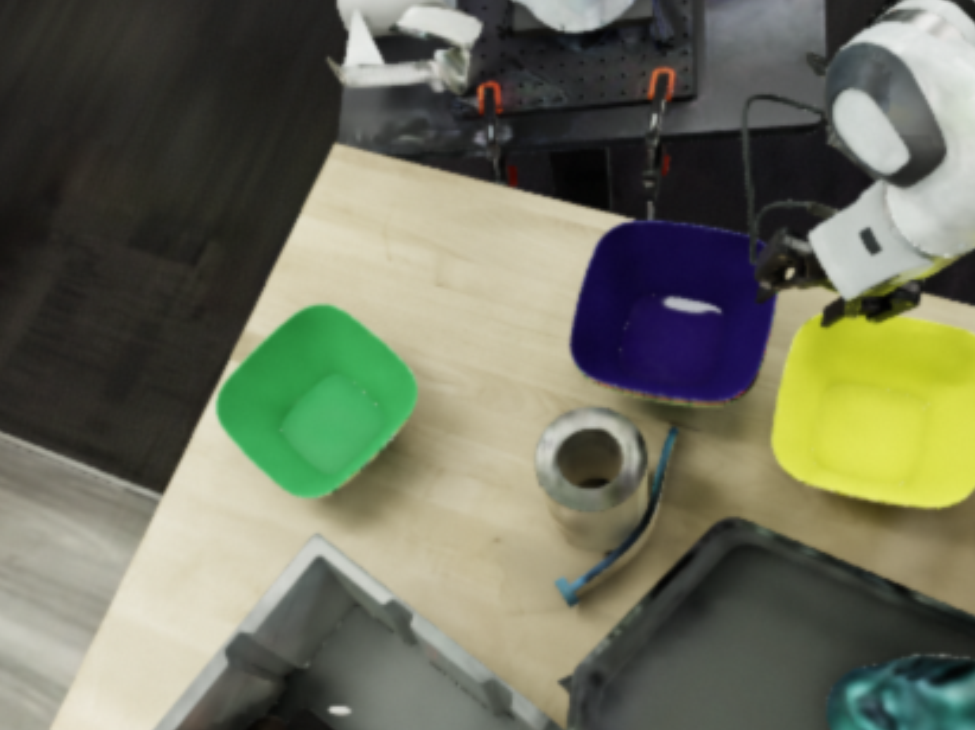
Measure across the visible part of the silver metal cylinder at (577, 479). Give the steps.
Actual span: about 10.2 cm
Edge pixels: (538, 479), (647, 479)
Span in the image = 647 - 538 = 109 px
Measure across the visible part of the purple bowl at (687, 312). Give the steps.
Actual span: about 19.9 cm
Edge pixels: (581, 291), (770, 329)
Span in the image = sqrt((770 - 581)^2 + (329 - 291)^2) = 193 px
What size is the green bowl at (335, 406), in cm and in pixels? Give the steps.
Actual span: about 19.9 cm
Edge pixels: (254, 464), (379, 339)
Span in the image = sqrt((379 - 254)^2 + (464 - 339)^2) = 177 px
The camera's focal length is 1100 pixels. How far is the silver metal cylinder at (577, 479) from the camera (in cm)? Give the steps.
Distance = focal length * actual span / span in the image = 1100 * 10.2 / 109 = 102.9 cm
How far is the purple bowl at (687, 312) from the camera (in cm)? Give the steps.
Distance = focal length * actual span / span in the image = 1100 * 19.9 / 193 = 113.4 cm
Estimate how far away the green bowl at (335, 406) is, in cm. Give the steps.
Distance = focal length * actual span / span in the image = 1100 * 19.9 / 177 = 123.7 cm
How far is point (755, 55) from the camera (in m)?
1.350
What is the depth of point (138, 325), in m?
2.456
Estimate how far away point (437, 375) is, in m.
1.290
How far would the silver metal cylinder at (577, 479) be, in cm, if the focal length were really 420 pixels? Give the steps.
Distance = focal length * actual span / span in the image = 420 * 10.2 / 109 = 39.3 cm
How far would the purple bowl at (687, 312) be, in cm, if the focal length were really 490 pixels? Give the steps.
Distance = focal length * actual span / span in the image = 490 * 19.9 / 193 = 50.5 cm
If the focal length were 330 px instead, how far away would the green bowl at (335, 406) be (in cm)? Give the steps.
Distance = focal length * actual span / span in the image = 330 * 19.9 / 177 = 37.1 cm
